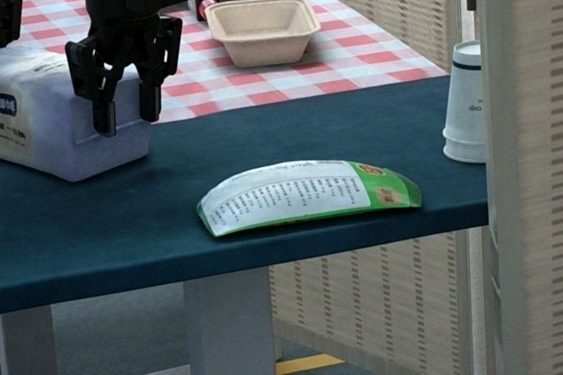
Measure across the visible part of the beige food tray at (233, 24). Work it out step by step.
True size ≈ 12.9 cm
Edge pixels: (212, 36), (320, 26)
Size in the image = √((320 − 212)² + (36 − 26)²) = 108 px
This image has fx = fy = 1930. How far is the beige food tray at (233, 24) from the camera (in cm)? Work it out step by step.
Depth = focal length × true size / size in the image = 1930 × 12.9 / 108 = 230.5 cm
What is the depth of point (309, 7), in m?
2.377
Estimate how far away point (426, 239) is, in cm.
289.6
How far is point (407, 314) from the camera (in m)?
2.970
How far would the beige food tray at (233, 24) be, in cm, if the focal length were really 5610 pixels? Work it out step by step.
Depth = focal length × true size / size in the image = 5610 × 12.9 / 108 = 670.1 cm
